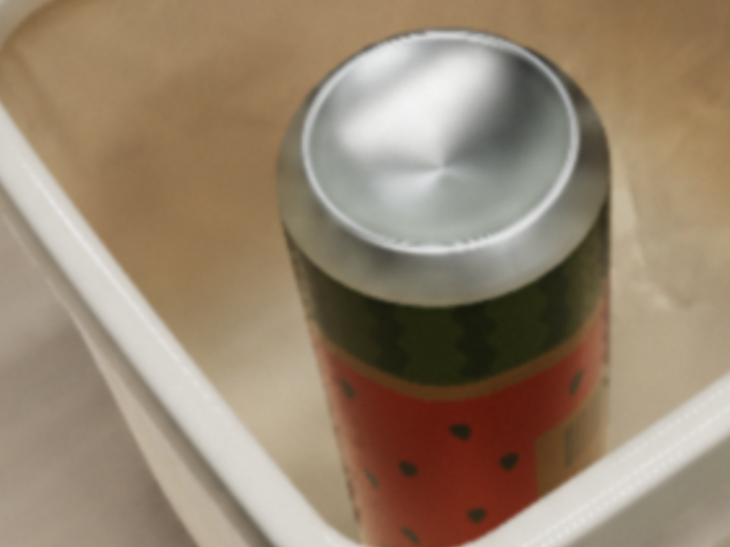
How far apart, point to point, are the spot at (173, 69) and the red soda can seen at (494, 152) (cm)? 10 cm.
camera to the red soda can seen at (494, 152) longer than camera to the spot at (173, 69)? No.
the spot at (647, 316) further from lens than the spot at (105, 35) Yes.
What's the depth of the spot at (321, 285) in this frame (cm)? 31 cm.
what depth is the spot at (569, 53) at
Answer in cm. 45 cm.
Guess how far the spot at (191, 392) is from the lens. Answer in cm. 29 cm.
